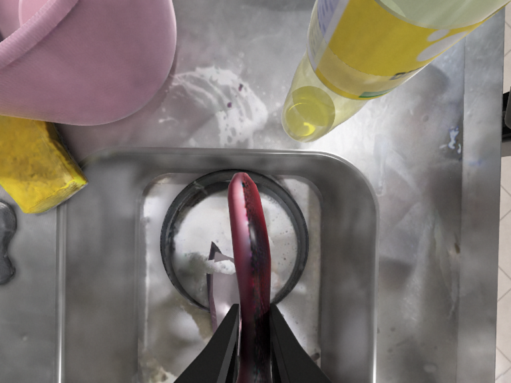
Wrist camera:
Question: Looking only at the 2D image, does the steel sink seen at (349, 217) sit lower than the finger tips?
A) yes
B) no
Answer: B)

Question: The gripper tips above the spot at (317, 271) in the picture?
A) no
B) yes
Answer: A)

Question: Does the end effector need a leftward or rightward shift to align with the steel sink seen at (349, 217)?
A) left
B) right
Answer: B)

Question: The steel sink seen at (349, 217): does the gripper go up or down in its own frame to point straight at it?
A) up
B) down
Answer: B)

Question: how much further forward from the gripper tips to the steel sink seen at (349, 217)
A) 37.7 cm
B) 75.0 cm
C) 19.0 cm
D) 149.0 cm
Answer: C)

